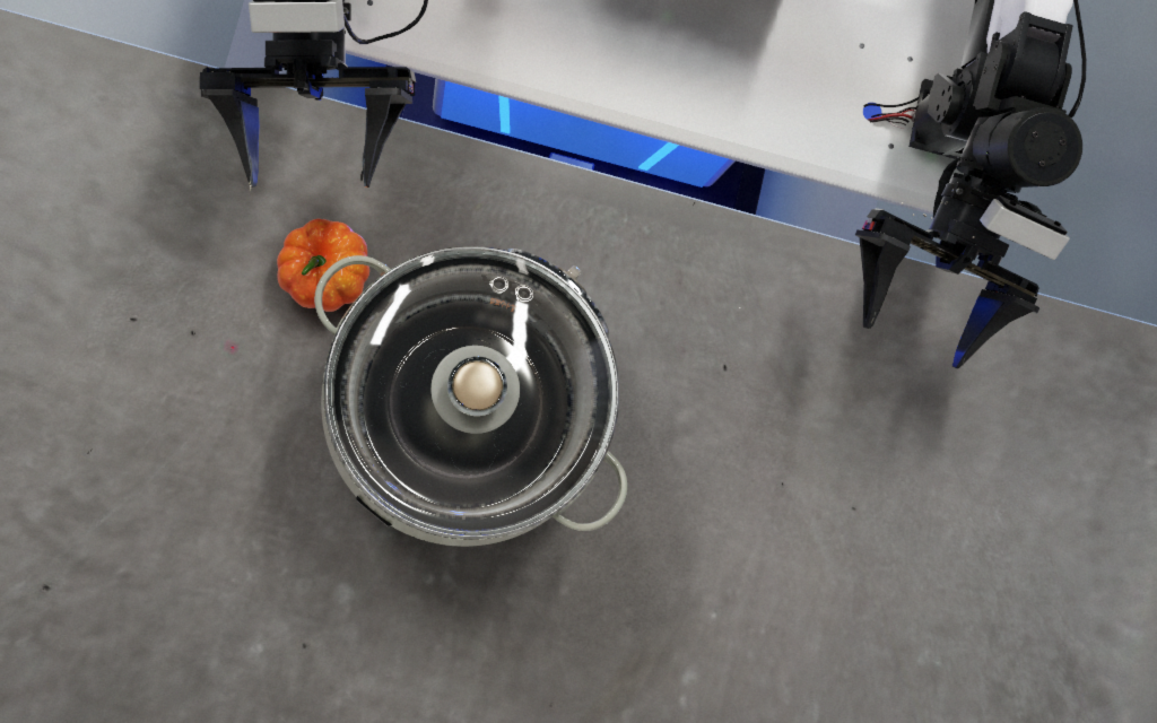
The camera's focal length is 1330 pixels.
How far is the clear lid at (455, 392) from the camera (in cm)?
106.3
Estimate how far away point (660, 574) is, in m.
1.207
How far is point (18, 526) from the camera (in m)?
1.133
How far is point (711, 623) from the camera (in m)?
1.207
